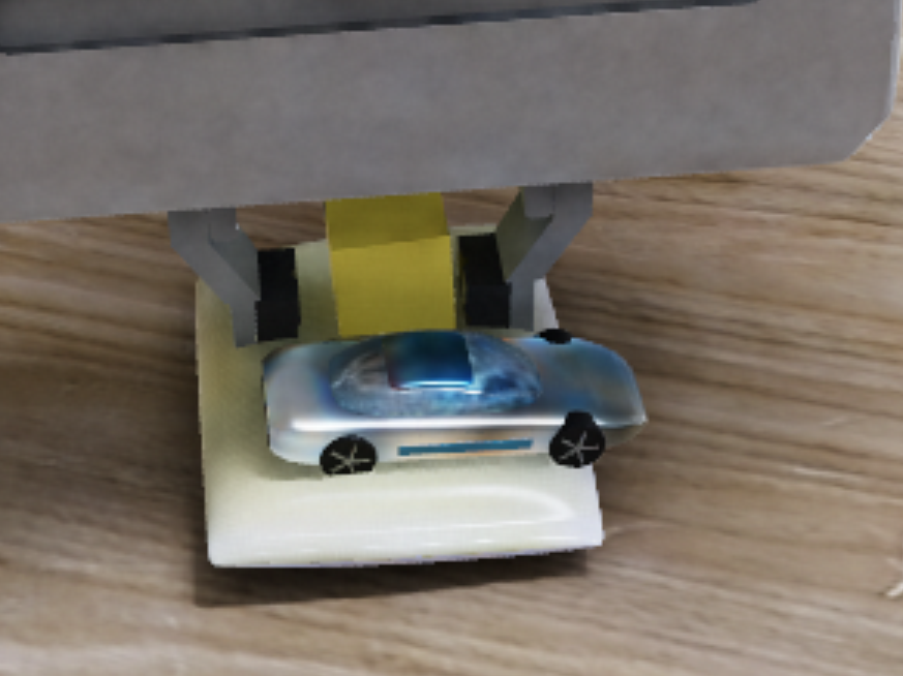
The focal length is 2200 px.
The real-world length of the toy car comes to approximately 3.0 in.
A gripper closing on the toy car needs an opening of about 1.1 in.
Seen from the camera, the toy car lies at a depth of 16.9 in.
